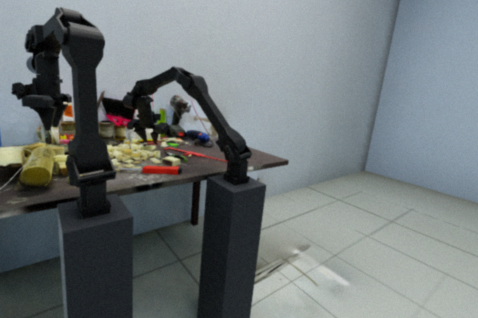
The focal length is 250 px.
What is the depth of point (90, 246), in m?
0.53
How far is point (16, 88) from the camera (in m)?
0.67
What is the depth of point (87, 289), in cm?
54.1
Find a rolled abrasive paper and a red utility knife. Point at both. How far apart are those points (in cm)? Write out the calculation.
Rolled abrasive paper: at (32, 174), depth ≈ 74.7 cm
Red utility knife: at (164, 170), depth ≈ 83.8 cm
Gap in the image plane ≈ 38.1 cm
Depth gap = 83.8 − 74.7 = 9.1 cm
Total distance = √(gap in the image plane² + depth gap²) = √(38.1² + 9.1²) = 39.2 cm
